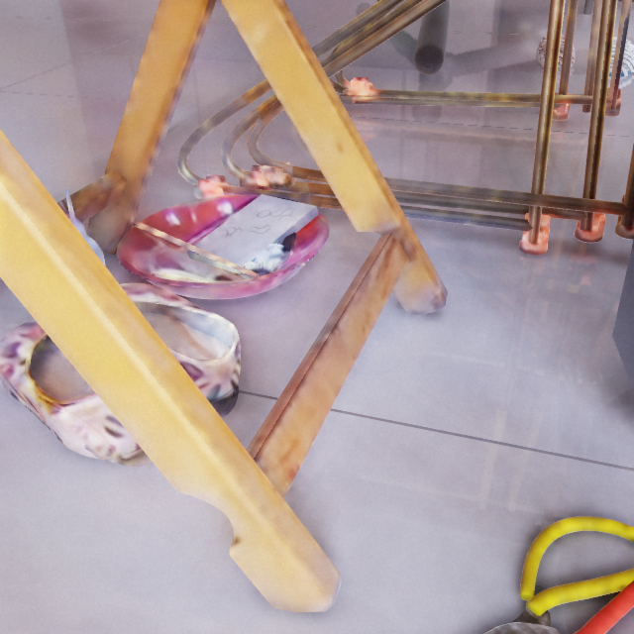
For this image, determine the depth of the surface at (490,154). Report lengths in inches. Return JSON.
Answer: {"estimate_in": 41.2}
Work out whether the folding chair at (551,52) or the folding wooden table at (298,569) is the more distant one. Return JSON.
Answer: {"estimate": "folding chair"}
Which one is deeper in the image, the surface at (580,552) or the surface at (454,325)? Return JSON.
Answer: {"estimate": "surface at (454,325)"}
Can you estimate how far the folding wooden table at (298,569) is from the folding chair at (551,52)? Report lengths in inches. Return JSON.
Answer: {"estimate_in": 21.8}
